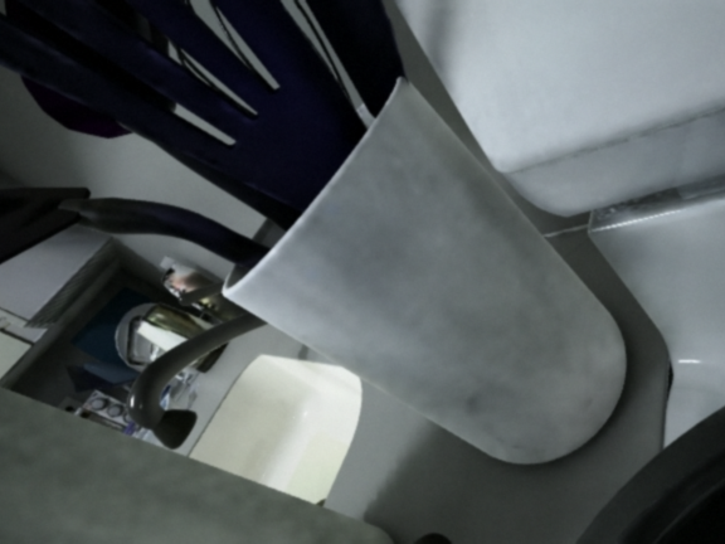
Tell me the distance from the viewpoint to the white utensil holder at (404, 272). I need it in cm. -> 12.1 cm.
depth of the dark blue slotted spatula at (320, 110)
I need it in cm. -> 11.3 cm.
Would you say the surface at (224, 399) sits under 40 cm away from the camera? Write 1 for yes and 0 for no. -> 0
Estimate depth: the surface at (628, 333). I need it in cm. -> 19.0 cm.
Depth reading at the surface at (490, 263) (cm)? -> 13.1 cm.
